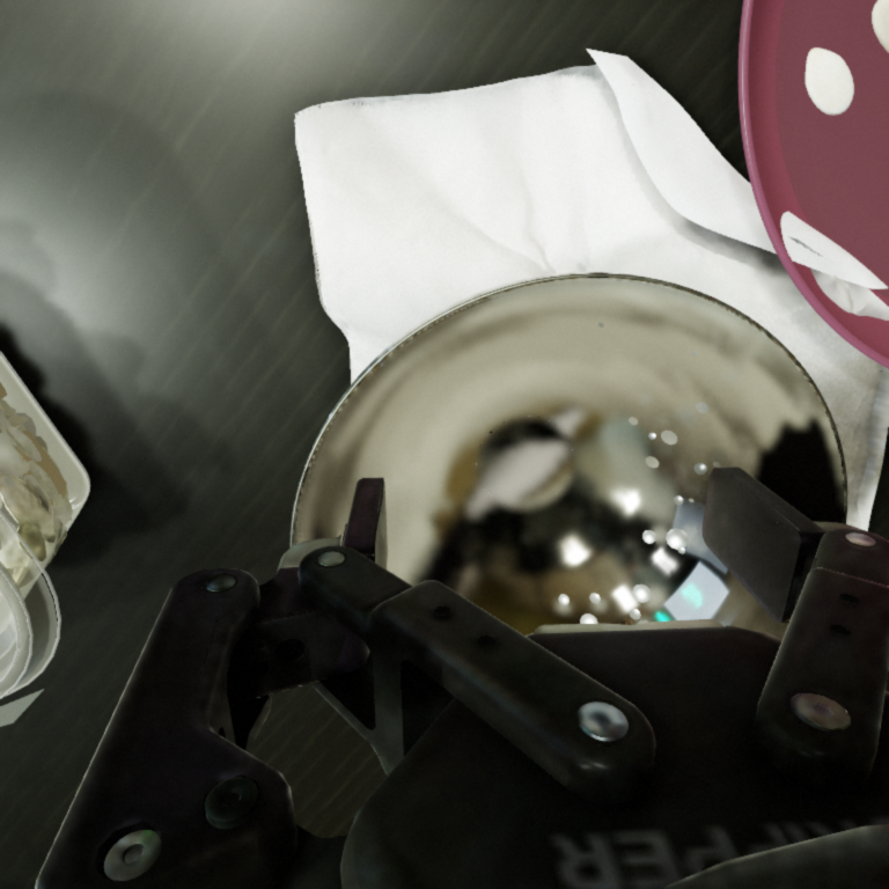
In which direction and by how much should the end effector translate sideways to align with the pumpkin seed located at x=831, y=88? Answer: 72 mm right
How much should the hand move up or down, in its own frame, to line up with the pumpkin seed located at x=831, y=88? Answer: 101 mm up
What's the z-distance of the pumpkin seed located at x=831, y=88 from the camera? Answer: 154 mm
